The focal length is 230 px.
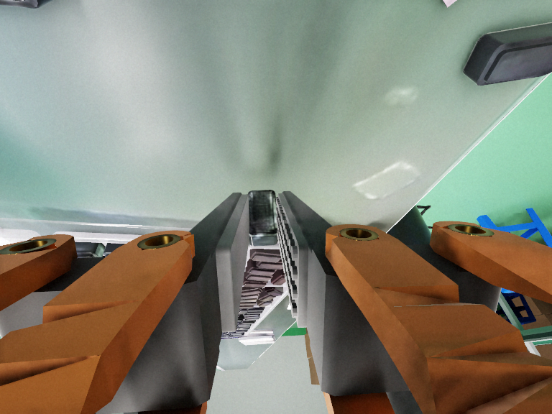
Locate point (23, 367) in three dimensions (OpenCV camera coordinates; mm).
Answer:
(-17, 11, 15)

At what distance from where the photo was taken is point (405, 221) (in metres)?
0.390

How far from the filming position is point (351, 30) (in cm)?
8.2

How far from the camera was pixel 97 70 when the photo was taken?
0.088 meters

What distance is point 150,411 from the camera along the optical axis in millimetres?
37

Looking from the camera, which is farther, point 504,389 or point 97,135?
point 97,135

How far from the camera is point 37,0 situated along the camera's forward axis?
6.3 cm

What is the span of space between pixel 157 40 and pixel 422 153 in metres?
0.140

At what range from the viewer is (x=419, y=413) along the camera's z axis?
26.8 centimetres

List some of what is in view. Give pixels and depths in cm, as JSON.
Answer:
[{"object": "black block", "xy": [497, 67], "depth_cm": 8.2}]

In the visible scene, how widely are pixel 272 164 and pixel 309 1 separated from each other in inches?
2.88

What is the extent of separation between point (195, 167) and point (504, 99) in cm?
15.8

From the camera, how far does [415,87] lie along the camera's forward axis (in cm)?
10.0

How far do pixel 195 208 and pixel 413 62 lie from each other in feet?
0.475

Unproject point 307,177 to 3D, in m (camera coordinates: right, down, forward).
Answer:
(0.020, -0.018, 0.143)

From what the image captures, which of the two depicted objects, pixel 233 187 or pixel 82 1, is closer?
pixel 82 1

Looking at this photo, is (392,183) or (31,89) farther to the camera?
(392,183)

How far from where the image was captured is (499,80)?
0.086 meters
